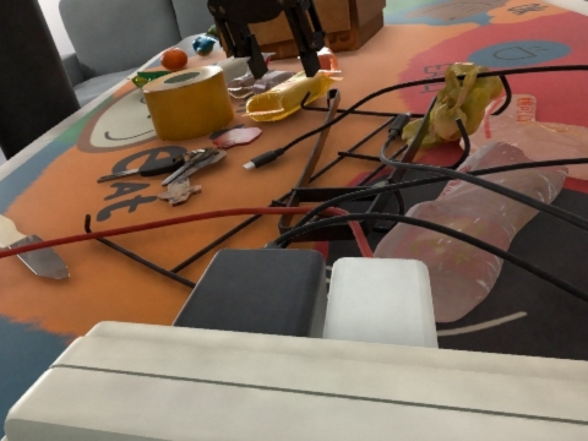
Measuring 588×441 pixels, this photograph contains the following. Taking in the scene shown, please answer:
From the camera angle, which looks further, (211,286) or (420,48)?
(420,48)

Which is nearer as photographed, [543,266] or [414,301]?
[414,301]

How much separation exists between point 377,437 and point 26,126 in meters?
0.734

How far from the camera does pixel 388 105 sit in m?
0.418

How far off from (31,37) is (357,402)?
2.389ft

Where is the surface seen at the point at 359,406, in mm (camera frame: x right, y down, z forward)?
(11, 32, 87)

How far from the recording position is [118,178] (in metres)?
0.386

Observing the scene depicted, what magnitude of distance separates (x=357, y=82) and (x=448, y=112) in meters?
0.211

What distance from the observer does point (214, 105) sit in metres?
0.438

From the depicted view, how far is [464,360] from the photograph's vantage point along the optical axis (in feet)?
0.321

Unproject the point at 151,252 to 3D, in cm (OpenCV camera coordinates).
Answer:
(-8.1, 1.8, 27.6)

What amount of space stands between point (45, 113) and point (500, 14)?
62.4cm

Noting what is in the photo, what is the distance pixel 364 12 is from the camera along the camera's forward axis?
62.2cm

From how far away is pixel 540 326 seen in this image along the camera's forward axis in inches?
7.05

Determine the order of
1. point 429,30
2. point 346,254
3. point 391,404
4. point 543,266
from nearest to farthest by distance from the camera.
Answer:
1. point 391,404
2. point 543,266
3. point 346,254
4. point 429,30

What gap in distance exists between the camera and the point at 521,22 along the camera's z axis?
0.583 meters

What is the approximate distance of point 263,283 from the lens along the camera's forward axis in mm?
150

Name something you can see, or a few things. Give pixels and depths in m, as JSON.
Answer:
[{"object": "yellow rice cracker pack", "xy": [276, 107], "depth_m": 0.419}, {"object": "yellow tape roll", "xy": [194, 91], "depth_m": 0.422}]
